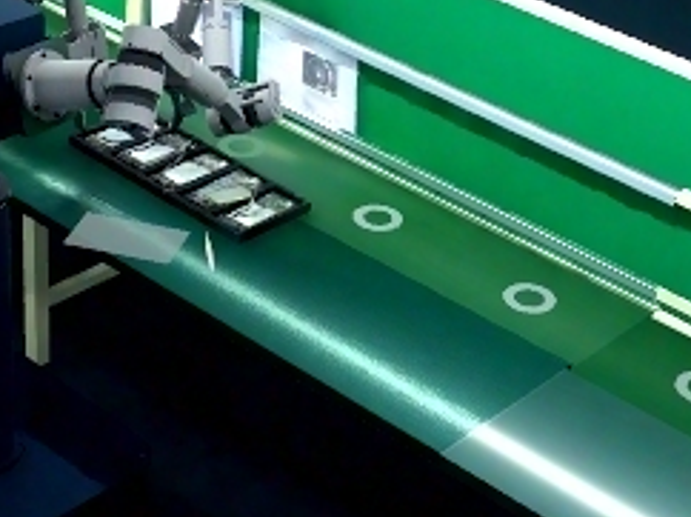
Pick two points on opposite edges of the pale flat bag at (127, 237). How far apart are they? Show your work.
Physical size ≈ 20.5 cm
Opposite edges: (74, 227), (179, 247)
Size in pixels = √((179 − 74)² + (247 − 227)²) = 107 px
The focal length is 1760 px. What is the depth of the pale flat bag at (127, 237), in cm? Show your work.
Distance from the camera = focal length × physical size ÷ size in pixels = 1760 × 20.5 ÷ 107 = 337.2 cm
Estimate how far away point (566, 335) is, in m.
3.159
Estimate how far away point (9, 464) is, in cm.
339.5
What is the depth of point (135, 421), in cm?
398.5
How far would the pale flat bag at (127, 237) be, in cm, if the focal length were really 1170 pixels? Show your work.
Distance from the camera = focal length × physical size ÷ size in pixels = 1170 × 20.5 ÷ 107 = 224.2 cm
